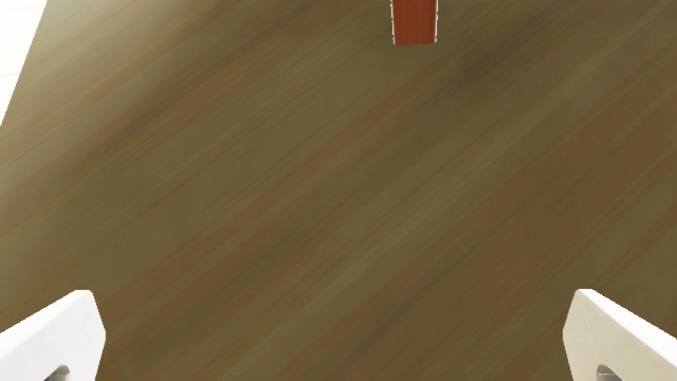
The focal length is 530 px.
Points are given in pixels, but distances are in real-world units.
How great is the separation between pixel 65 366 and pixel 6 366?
0.02 metres

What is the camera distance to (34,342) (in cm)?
8.8

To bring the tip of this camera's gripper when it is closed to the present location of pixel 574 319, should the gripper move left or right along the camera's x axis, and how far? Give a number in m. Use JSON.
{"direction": "right", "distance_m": 0.050}

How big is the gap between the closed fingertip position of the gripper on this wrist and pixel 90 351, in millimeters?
50

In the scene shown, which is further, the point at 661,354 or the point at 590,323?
the point at 590,323

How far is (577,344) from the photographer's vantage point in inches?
4.24

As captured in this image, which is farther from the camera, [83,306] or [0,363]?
[83,306]

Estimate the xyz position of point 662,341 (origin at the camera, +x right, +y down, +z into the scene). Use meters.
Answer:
(0.052, 0.024, 0.084)

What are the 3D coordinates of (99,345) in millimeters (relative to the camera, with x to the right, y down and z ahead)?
(-51, 33, 112)

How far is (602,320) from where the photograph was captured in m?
0.10

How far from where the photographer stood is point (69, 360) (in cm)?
9.9

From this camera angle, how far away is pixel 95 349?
0.361 ft

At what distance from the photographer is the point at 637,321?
9.2 centimetres

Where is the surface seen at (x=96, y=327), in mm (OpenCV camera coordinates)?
(-51, 29, 110)

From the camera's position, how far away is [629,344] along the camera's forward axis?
0.290 feet

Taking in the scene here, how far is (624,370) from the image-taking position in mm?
90

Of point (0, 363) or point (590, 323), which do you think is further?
point (590, 323)

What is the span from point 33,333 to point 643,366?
0.10 metres

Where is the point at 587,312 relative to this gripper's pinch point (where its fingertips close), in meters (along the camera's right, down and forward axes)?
(0.050, -0.002, -0.009)

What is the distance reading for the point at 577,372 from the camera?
10.8 cm

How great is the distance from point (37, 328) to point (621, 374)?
101 mm

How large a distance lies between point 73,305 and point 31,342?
14mm
